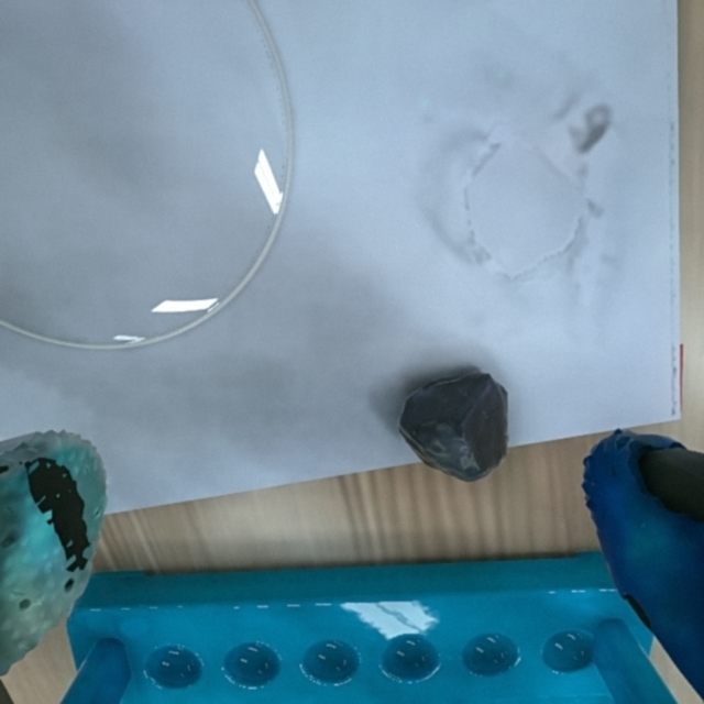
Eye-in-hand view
Quick one: depth of the dark gray mineral at (442, 416) in centimetres? Answer: 10.9 cm
Which one's nearer, the surface at (221, 693) or the surface at (315, 8)? Answer: the surface at (315, 8)
hey which is further back, the surface at (479, 198) or the surface at (579, 586) Answer: the surface at (579, 586)
